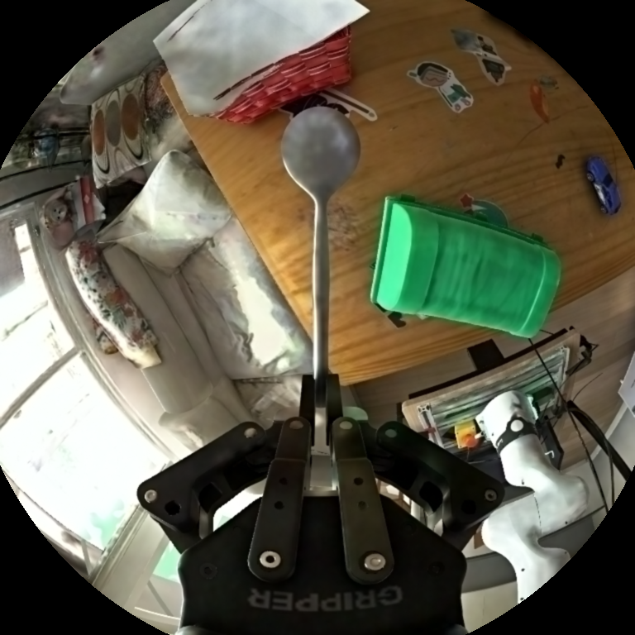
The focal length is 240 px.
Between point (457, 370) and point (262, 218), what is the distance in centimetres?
149.1

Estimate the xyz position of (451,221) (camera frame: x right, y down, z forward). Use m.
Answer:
(0.078, -0.056, 0.117)

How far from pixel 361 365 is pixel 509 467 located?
47.4 centimetres

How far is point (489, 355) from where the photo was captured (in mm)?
626

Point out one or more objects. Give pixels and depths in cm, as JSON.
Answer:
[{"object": "silver spoon", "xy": [310, 162], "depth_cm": 8.3}, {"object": "flowered pillow", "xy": [113, 322], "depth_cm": 80.2}, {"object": "white paper", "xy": [203, 80], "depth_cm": 10.1}, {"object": "green box container", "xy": [520, 274], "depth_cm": 10.6}, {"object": "patterned cushion", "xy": [109, 151], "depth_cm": 52.4}, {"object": "red basket", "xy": [293, 84], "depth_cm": 12.8}]

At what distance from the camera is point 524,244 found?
108 mm

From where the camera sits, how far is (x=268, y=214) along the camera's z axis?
0.227 meters

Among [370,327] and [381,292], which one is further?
[370,327]

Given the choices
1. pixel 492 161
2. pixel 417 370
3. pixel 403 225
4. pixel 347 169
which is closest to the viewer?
pixel 347 169

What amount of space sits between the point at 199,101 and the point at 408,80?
0.585ft

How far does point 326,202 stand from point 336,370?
23.9cm

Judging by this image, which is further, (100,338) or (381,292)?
(100,338)

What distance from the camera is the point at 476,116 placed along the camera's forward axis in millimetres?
131

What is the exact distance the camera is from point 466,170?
16.1 cm

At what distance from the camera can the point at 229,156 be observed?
0.667 ft

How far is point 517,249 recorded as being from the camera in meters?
0.105

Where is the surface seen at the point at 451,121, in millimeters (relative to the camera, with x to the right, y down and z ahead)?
(121, -176, 142)

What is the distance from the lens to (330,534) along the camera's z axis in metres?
0.049
